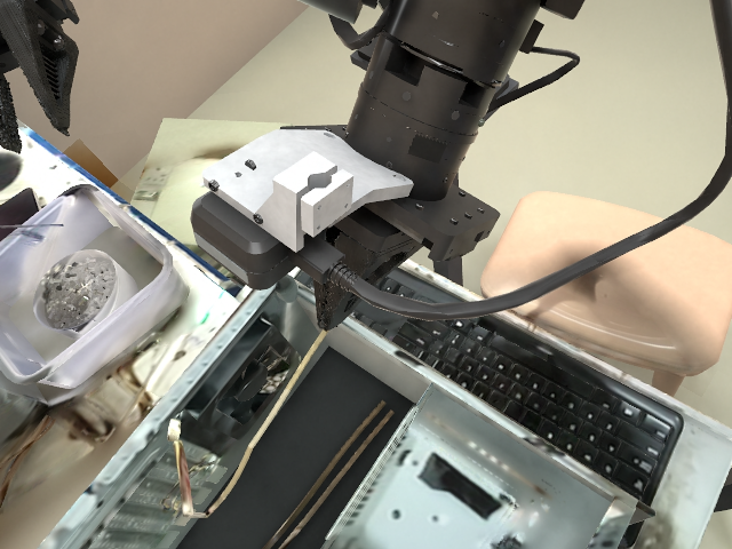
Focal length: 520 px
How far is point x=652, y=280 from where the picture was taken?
It's about 102.2 cm away.
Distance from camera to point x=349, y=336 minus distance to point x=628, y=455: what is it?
Just about -9.2 cm.
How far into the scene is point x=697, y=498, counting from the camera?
Somewhere near 48.2 cm.
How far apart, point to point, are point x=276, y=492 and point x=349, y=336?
That's roughly 16.5 cm.
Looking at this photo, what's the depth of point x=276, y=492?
45.5 cm from the camera.
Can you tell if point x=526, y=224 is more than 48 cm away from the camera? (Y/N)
Y
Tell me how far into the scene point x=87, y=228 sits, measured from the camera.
Estimated at 62.4 cm.
